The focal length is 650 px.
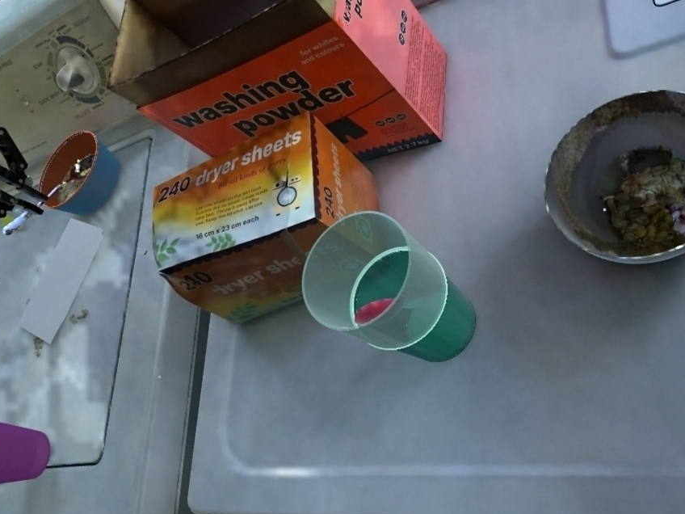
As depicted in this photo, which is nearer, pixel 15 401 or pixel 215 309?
pixel 215 309

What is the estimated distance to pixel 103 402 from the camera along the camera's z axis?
2.470 feet

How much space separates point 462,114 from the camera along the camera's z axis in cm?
61.4

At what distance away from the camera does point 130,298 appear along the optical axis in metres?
0.793

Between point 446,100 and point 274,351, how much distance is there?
295mm

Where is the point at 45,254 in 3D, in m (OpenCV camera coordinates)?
(-0.429, -0.003, 0.926)

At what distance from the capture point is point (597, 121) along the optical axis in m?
0.481

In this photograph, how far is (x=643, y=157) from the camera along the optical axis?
1.614 ft

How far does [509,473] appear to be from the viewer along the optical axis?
0.469 meters

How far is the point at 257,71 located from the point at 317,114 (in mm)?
76

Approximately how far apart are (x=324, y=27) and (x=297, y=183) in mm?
120

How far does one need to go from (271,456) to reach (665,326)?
347 millimetres

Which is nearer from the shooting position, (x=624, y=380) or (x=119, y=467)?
(x=624, y=380)

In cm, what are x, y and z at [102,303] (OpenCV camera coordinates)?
(-30.7, 5.9, 81.8)

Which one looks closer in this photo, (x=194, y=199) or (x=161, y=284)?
(x=194, y=199)

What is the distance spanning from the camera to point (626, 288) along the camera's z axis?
476 millimetres

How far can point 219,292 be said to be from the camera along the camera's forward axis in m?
0.604
